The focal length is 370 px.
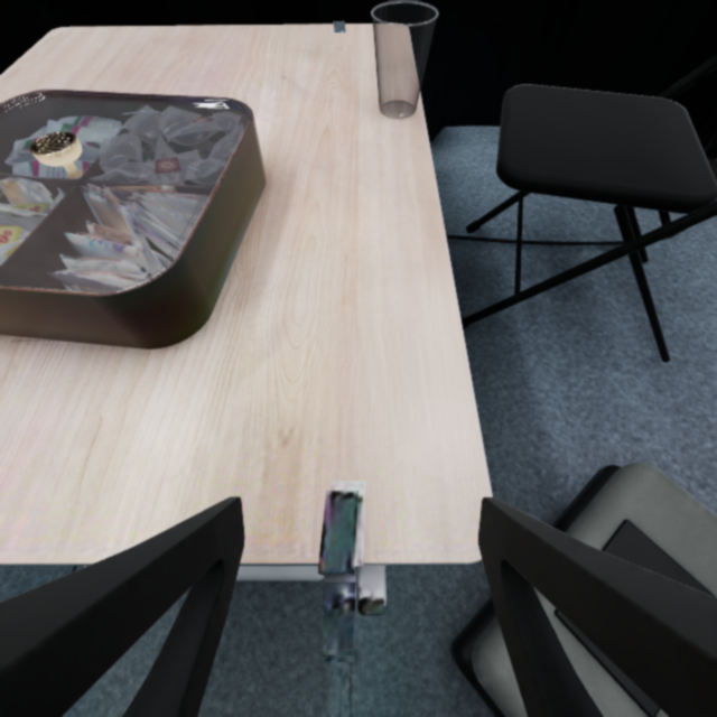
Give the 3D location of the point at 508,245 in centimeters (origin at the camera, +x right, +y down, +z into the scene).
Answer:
(49.2, -37.1, 122.9)

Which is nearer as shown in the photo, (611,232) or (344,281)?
(344,281)

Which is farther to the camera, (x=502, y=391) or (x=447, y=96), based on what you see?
(x=447, y=96)

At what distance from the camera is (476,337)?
1036mm

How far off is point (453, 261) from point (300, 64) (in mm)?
761

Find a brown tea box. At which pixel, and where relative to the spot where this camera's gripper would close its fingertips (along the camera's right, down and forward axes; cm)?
(104,319), offset (-17.3, -6.7, 15.7)

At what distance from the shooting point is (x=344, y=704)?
0.638 meters

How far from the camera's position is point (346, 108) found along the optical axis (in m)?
0.480

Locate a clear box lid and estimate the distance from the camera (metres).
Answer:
(78, 220), 0.276 metres

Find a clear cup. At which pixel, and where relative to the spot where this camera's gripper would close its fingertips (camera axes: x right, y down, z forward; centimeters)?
(408, 44), offset (5.2, -37.2, 29.6)

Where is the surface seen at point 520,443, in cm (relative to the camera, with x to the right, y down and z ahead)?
(38.0, 19.9, 87.7)

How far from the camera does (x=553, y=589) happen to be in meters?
0.061

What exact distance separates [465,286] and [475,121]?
3.099ft

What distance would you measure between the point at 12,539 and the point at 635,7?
1925 mm

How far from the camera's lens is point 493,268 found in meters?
1.176

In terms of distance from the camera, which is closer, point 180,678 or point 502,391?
point 180,678

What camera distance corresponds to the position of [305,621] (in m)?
0.700

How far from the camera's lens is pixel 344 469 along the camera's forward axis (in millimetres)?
237

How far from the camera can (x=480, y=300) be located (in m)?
1.106

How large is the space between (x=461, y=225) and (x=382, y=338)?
1.137 meters
